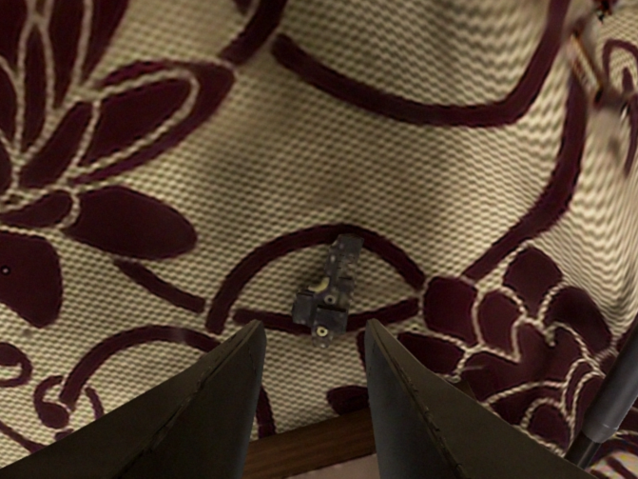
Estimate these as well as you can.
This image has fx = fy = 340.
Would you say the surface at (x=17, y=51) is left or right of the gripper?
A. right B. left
B. left
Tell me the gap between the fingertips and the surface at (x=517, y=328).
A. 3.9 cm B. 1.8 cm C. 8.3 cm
C. 8.3 cm
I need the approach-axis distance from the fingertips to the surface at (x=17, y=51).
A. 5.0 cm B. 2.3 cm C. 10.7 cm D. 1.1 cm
A. 5.0 cm
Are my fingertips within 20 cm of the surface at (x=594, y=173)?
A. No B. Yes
B. Yes
